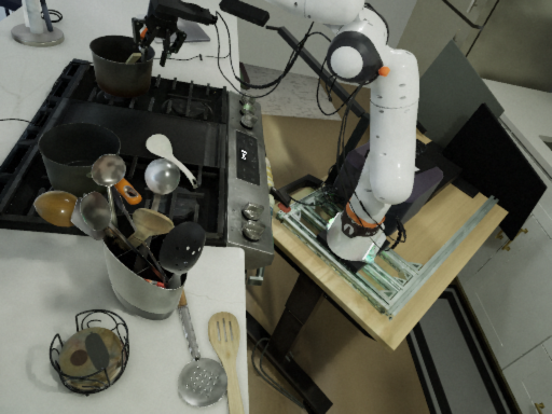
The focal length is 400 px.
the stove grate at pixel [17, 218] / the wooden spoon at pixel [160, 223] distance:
18.1 in.
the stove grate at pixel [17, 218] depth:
34.3 in.
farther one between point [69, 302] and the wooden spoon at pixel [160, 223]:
Point [69, 302].
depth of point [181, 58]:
64.0 in.
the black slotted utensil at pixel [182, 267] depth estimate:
22.0 in.
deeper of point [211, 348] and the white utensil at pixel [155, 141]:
The white utensil at pixel [155, 141].
